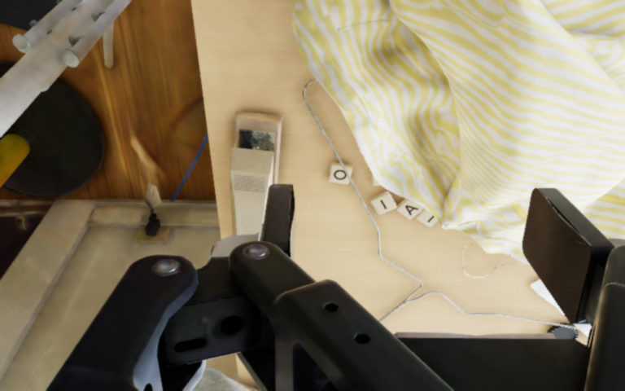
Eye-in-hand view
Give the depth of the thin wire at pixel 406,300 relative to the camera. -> 57.9 centimetres.
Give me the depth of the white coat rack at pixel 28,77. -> 60.1 centimetres.
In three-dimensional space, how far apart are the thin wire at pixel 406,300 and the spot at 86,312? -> 82.3 centimetres.
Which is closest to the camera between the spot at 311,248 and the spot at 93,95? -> The spot at 311,248.
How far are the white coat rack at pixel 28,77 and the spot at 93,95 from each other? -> 71.9 centimetres.
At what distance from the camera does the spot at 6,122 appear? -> 55.2 centimetres.
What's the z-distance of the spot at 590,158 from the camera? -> 35.6 centimetres.
